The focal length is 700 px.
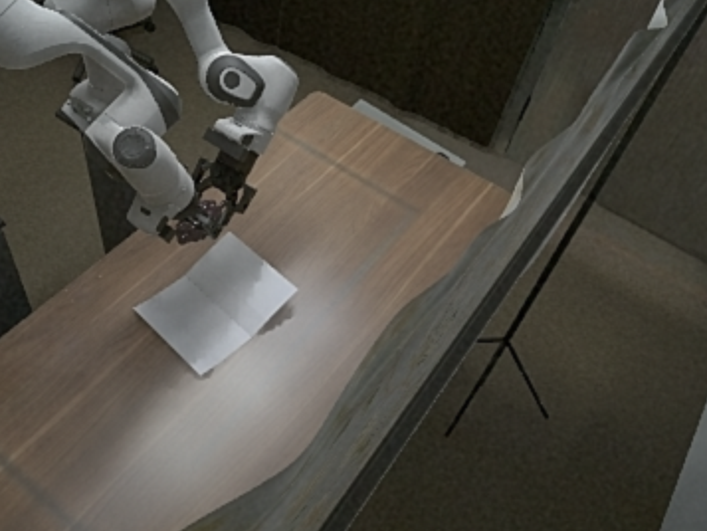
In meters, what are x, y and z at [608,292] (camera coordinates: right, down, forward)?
(0.981, 0.104, 2.837)

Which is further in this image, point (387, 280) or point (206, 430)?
point (387, 280)

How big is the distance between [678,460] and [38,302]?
2245 mm

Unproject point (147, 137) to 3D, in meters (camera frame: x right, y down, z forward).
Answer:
(-0.324, -0.200, 1.059)

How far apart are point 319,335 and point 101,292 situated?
0.476 metres

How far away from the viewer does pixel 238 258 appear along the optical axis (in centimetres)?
150.6

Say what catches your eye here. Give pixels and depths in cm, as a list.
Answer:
- white paper (234, 312): 145.8 cm

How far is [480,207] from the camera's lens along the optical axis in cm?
177.8

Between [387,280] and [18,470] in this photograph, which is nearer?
[18,470]

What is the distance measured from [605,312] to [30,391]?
2.161 m

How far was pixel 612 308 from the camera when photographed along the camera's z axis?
2.789m

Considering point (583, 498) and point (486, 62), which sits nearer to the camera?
point (583, 498)

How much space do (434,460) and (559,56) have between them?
5.363ft

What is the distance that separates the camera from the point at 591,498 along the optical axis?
7.491 feet

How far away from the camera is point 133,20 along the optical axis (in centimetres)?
153.9

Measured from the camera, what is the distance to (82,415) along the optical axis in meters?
1.270

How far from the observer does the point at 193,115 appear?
3133 millimetres

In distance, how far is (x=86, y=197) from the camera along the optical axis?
2.734m
